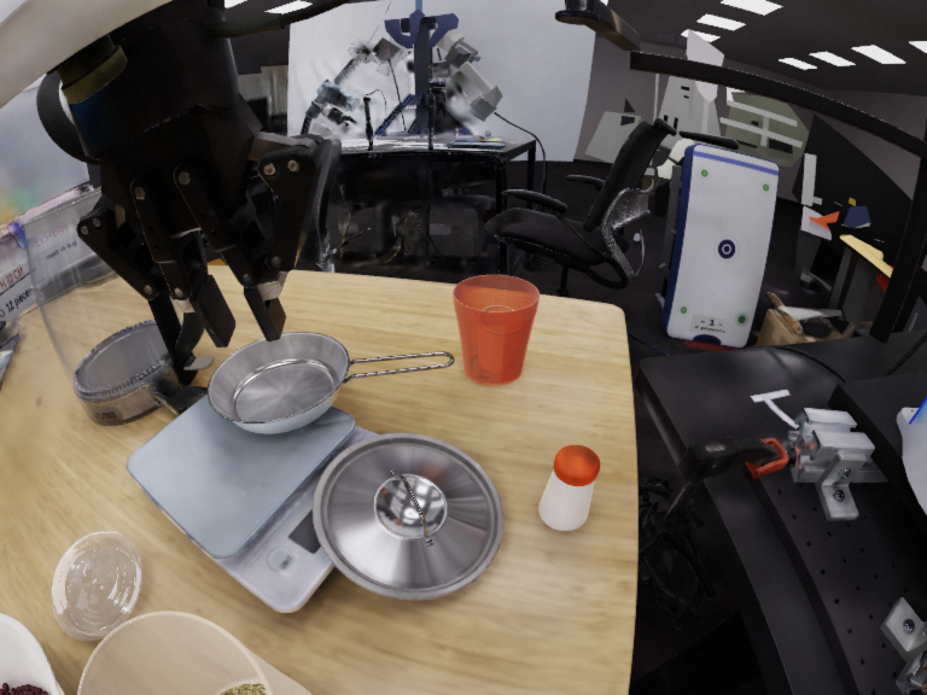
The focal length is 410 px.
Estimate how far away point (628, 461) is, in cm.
29.5
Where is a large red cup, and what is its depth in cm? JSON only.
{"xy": [485, 358], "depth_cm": 35.6}
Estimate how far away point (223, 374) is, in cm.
31.3
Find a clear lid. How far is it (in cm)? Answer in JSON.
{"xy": [95, 593], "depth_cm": 15.9}
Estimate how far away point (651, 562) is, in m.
0.348
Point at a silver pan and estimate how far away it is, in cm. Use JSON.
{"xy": [258, 399], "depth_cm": 31.4}
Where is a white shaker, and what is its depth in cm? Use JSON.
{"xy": [577, 463], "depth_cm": 22.7}
